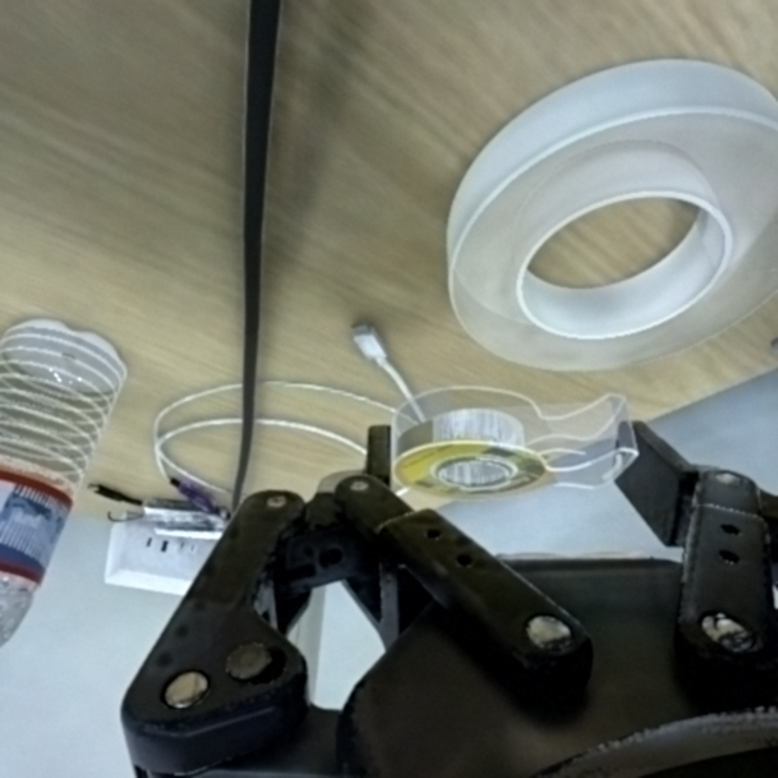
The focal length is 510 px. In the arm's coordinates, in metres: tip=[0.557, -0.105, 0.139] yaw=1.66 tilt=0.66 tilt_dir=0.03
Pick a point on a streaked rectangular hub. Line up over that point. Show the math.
Streaked rectangular hub: at (187, 509)
Spot straight below the gripper: (485, 296)
Error right in the picture ≈ -0.252 m
Error up in the picture ≈ -0.326 m
Picture right, in the arm's axes = (cos(yaw), sin(yaw)) = (cos(1.66), sin(1.66)) = (-0.089, 0.996)
Picture up, in the arm's axes = (-sin(yaw), cos(yaw)) = (-0.996, -0.089)
Move = error right × picture right + error up × picture up = -0.252 × (-0.089, 0.996) + (-0.326) × (-0.996, -0.089) = (0.347, -0.222) m
New position = tip + move = (0.557, -0.105) + (0.347, -0.222) = (0.904, -0.327) m
Distance to move = √(0.347² + (-0.222)²) = 0.412 m
Lined up before moving (within 0.02 m)? 0.412 ≥ 0.02, so no
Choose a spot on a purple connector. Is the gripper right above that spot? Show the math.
Purple connector: at (202, 497)
Spot straight below the gripper: (485, 296)
Error right in the picture ≈ -0.227 m
Error up in the picture ≈ -0.296 m
Picture right, in the arm's axes = (cos(yaw), sin(yaw)) = (cos(1.66), sin(1.66)) = (-0.089, 0.996)
Picture up, in the arm's axes = (-sin(yaw), cos(yaw)) = (-0.996, -0.089)
Move = error right × picture right + error up × picture up = -0.227 × (-0.089, 0.996) + (-0.296) × (-0.996, -0.089) = (0.315, -0.200) m
New position = tip + move = (0.557, -0.105) + (0.315, -0.200) = (0.872, -0.305) m
Distance to move = √(0.315² + (-0.200)²) = 0.373 m
Lined up (within 0.02 m)? 0.373 ≥ 0.02, so no
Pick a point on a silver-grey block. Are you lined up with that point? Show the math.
Silver-grey block: at (218, 521)
Spot straight below the gripper: (485, 296)
Error right in the picture ≈ -0.224 m
Error up in the picture ≈ -0.338 m
Picture right, in the arm's axes = (cos(yaw), sin(yaw)) = (cos(1.66), sin(1.66)) = (-0.089, 0.996)
Picture up, in the arm's axes = (-sin(yaw), cos(yaw)) = (-0.996, -0.089)
Move = error right × picture right + error up × picture up = -0.224 × (-0.089, 0.996) + (-0.338) × (-0.996, -0.089) = (0.357, -0.193) m
New position = tip + move = (0.557, -0.105) + (0.357, -0.193) = (0.914, -0.298) m
Distance to move = √(0.357² + (-0.193)²) = 0.406 m
Lined up (within 0.02 m)? 0.406 ≥ 0.02, so no
